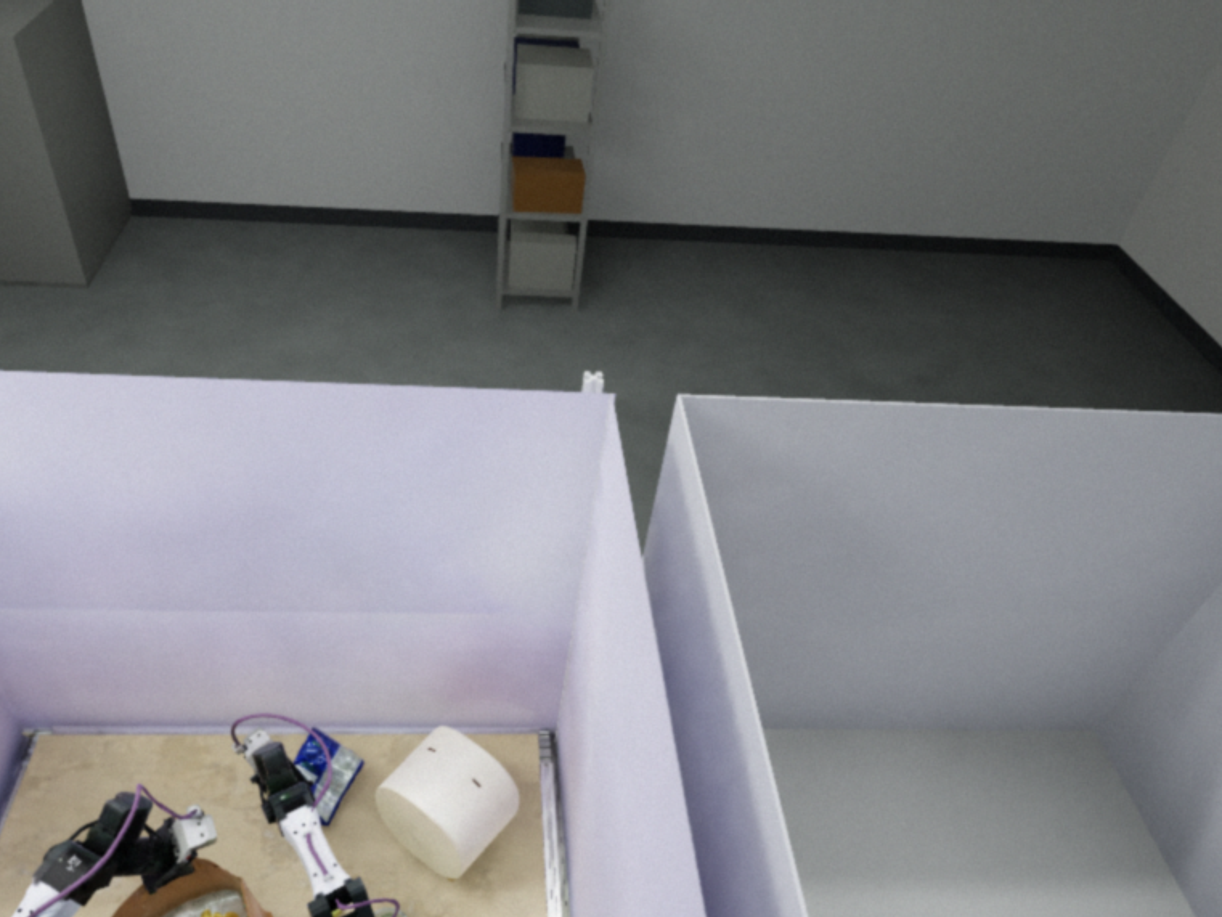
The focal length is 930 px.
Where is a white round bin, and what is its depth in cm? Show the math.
Position in the image: (434, 810)
Endpoints: (406, 759), (489, 843)
Span in pixels = √((489 − 406)² + (843 − 759)²) = 118 px
True span ≈ 23.0 cm
Depth = focal length × true span / span in pixels = 930 × 23.0 / 118 = 181.3 cm
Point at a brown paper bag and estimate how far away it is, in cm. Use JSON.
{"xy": [217, 880], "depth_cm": 165.4}
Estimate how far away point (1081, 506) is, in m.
1.732
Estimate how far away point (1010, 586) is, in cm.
188.4
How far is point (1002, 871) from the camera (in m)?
1.990
